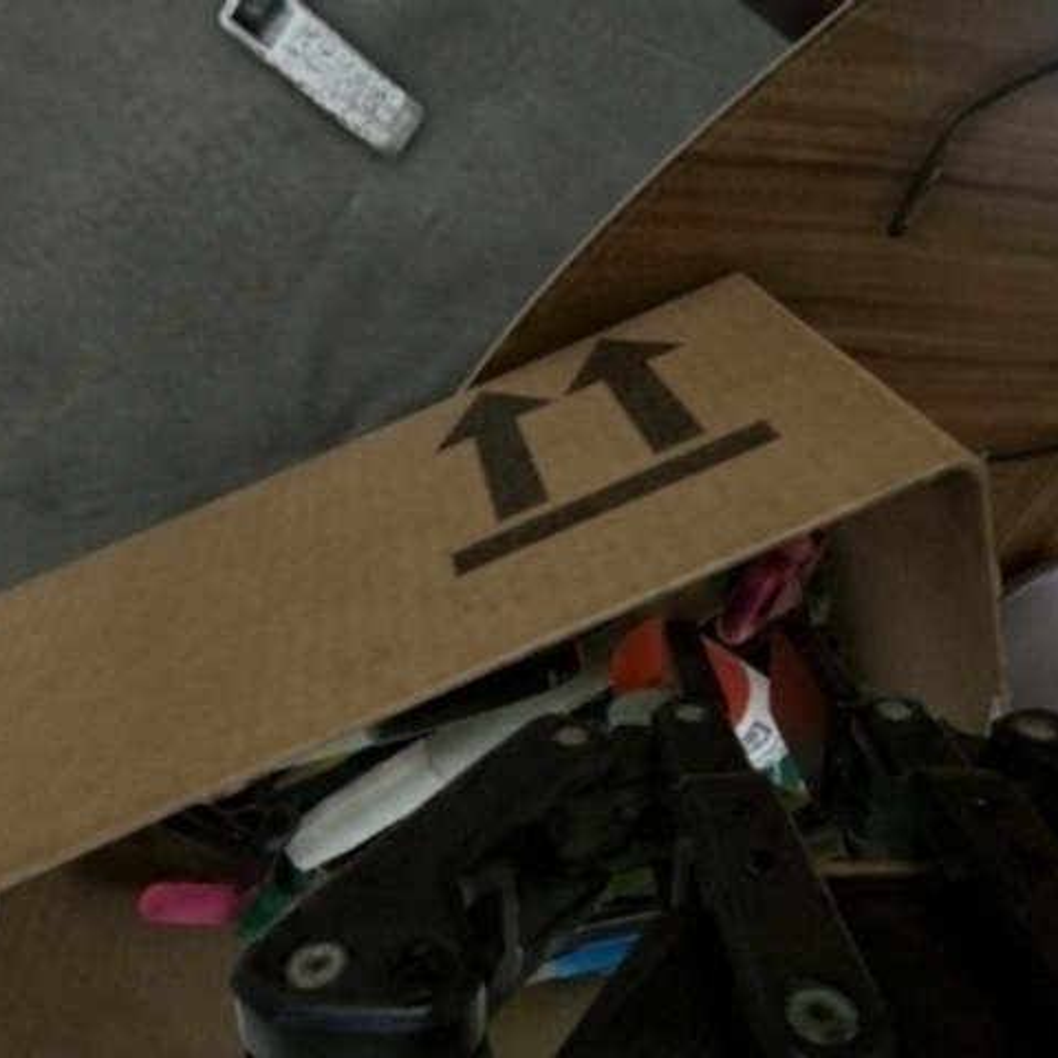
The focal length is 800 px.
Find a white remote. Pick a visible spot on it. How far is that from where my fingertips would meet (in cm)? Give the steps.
Where the fingertips would meet: pixel (732, 664), depth ~ 16.8 cm
White remote: pixel (349, 100), depth ~ 58.1 cm
Ahead = object depth - fingertip depth = 58.1 - 16.8 = 41.3 cm
Right of the fingertips ~ -19.5 cm
Down from the fingertips ~ -33.8 cm
Straight-line distance = sqrt(ahead**2 + right**2 + down**2) = sqrt(41.3**2 + (-19.5)**2 + (-33.8)**2) = 56.8 cm
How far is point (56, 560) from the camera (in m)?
0.736
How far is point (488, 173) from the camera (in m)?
0.633
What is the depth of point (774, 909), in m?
0.077
